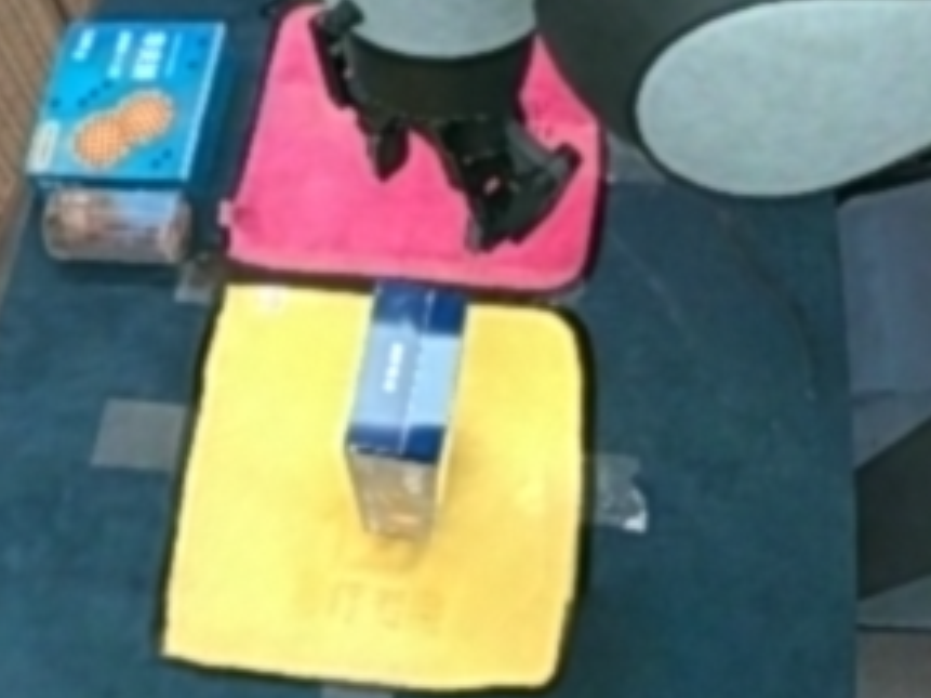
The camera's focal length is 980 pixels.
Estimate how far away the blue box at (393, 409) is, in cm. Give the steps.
Real size ≈ 5.5 cm
Edge pixels: (350, 402), (453, 419)
Size in the image = √((453 − 350)² + (419 − 402)²) = 104 px
Depth = focal length × real size ÷ size in the image = 980 × 5.5 ÷ 104 = 51.8 cm
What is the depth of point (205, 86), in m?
0.77
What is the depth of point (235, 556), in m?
0.69
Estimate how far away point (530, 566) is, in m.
0.70
